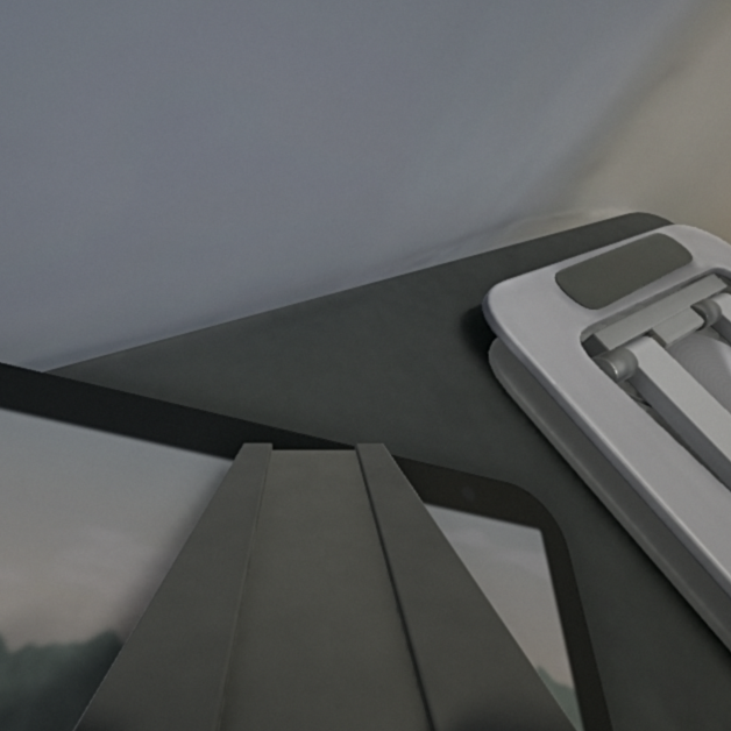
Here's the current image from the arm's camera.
camera to the white folded tablet stand @ x=714, y=487 distance pls
I need it in cm. Leave out the unit. Answer: 13.2
Is pixel x=608, y=477 or is pixel x=63, y=448 the farther one from the camera? Answer: pixel x=608, y=477
Looking at this photo, what's the depth of pixel x=703, y=475? I need it in cm. Leave out the unit. Answer: 13.3
How far off is pixel x=107, y=589 from whoever took this picture? I need it in cm. Leave out the unit. Answer: 8.2
What's the depth of pixel x=187, y=496 in this frame? I need it in cm. Leave out the unit. Answer: 9.4
Pixel x=107, y=589 and pixel x=703, y=475: distance? I need it in cm. Leave out the unit. Answer: 12.6
